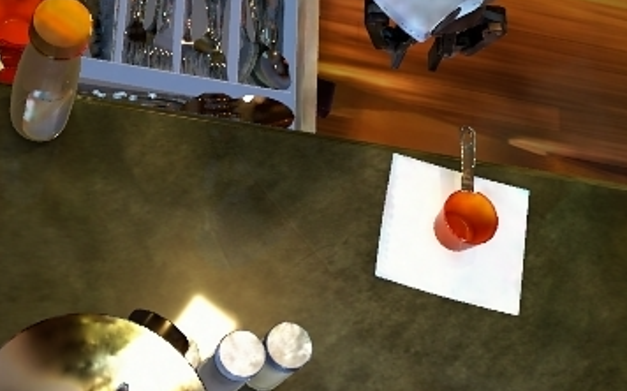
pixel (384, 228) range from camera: 1.21 m
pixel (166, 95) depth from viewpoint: 1.34 m
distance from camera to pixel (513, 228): 1.26 m
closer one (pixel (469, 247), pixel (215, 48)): pixel (469, 247)
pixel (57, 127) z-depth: 1.10 m
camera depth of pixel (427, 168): 1.26 m
